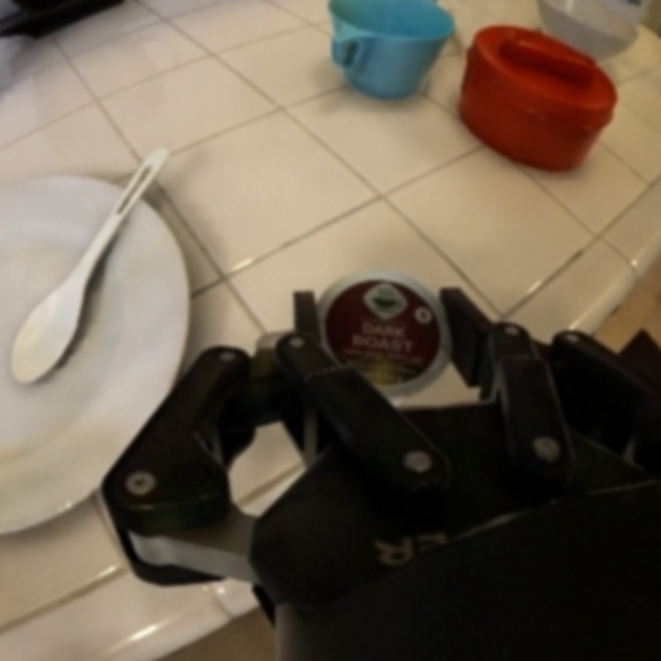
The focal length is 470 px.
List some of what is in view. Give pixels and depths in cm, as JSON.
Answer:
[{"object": "red lidded container", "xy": [544, 92], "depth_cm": 26.7}, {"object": "white spoon", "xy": [50, 346], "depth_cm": 20.6}]

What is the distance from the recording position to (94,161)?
0.930 ft

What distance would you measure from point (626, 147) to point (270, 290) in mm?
346

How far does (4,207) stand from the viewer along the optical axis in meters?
0.23

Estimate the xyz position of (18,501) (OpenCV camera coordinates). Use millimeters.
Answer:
(-129, 74, 158)

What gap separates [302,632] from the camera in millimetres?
50

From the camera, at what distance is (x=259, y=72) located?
13.55 inches

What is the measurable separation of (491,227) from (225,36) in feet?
1.00

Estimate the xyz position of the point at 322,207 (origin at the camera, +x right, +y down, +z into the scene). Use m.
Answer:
(-0.004, -0.073, 0.274)

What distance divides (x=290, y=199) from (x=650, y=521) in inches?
10.31

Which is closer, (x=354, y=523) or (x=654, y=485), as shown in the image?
(x=654, y=485)

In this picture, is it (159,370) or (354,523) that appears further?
(159,370)

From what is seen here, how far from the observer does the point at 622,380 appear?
0.354 feet

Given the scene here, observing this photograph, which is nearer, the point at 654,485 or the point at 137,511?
the point at 654,485

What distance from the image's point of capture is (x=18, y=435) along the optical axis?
0.604 feet

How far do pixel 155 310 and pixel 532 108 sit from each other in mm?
265

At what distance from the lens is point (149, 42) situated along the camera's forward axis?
1.211 ft

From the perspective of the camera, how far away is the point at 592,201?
0.30 meters
